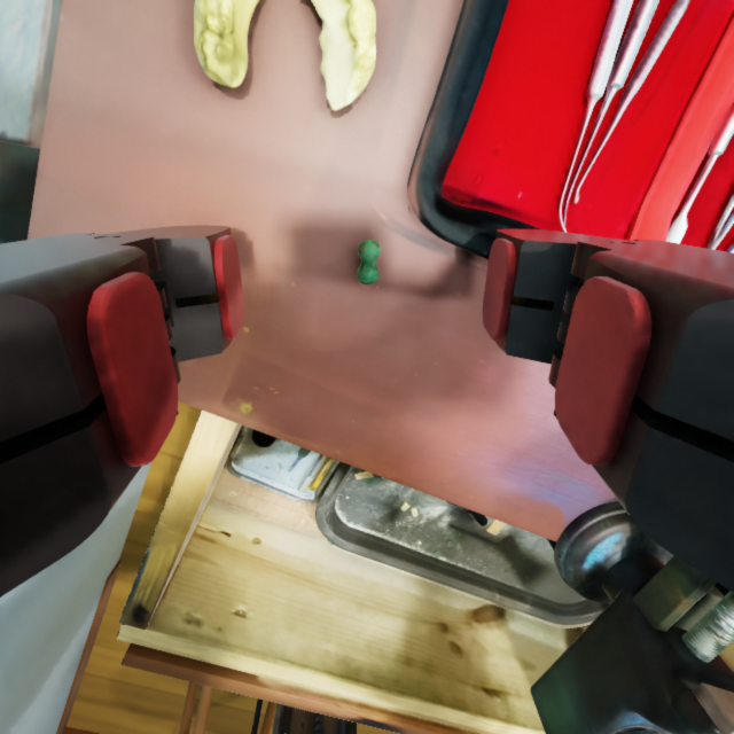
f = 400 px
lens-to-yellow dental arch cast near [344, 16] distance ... 14.6 centimetres
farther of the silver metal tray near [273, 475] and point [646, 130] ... the silver metal tray near [273, 475]
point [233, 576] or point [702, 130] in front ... point [702, 130]
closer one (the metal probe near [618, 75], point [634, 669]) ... the metal probe near [618, 75]
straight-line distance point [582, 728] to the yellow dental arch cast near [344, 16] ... 35.0 centimetres
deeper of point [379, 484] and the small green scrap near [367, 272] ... point [379, 484]
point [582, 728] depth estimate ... 21.4 centimetres
